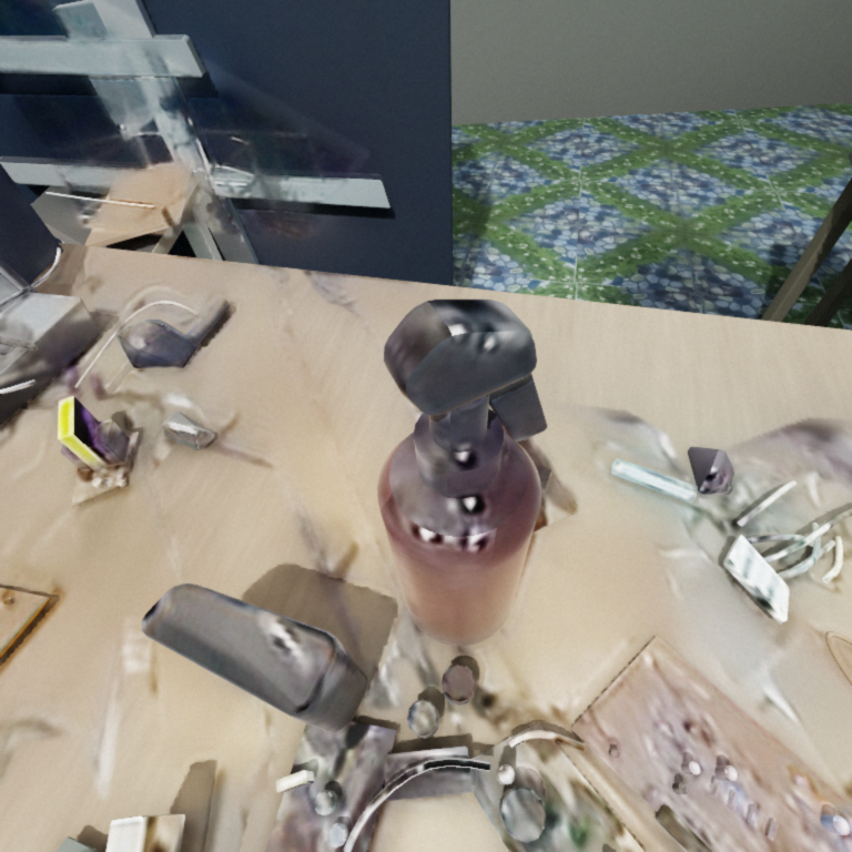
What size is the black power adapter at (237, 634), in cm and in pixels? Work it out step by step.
True size ≈ 10.1 cm
Edge pixels: (164, 593), (360, 702)
Apparent size = √((360 - 164)² + (702 - 593)²) = 224 px
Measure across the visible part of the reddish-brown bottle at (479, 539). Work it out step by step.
True size ≈ 5.1 cm
Edge pixels: (388, 539), (530, 539)
Apparent size = 530 - 388 = 142 px
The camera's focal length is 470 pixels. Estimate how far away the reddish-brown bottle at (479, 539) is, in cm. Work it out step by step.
Distance = focal length · true size / apparent size = 470 · 5.1 / 142 = 16.9 cm
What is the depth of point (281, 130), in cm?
97.1
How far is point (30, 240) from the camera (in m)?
0.479
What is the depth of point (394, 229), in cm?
116.6
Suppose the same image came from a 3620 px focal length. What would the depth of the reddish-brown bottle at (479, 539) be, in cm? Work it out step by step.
Distance = focal length · true size / apparent size = 3620 · 5.1 / 142 = 130.0 cm
